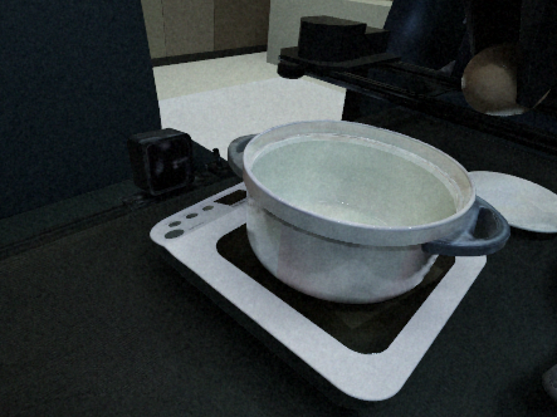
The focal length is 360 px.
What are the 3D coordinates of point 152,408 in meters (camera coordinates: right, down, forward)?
(-0.061, 0.097, 0.162)

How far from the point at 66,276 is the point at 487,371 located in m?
0.261

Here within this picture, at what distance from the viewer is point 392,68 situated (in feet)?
2.507

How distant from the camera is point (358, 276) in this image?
0.536 ft

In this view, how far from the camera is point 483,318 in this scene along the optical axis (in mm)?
234

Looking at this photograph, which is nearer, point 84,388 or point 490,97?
point 84,388

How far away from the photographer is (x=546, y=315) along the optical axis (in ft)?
0.795

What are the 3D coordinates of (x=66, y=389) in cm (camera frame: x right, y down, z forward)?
(-10.6, 9.0, 16.4)

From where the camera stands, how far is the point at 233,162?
202 millimetres

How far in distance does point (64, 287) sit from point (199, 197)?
13.5 centimetres

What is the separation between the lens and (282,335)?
16.6 cm

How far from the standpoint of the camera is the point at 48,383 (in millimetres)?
165

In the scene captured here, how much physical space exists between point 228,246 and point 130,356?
8.2cm

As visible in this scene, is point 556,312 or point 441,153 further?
point 556,312

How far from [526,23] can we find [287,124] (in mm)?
140

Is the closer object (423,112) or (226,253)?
(226,253)

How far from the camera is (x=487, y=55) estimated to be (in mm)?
251
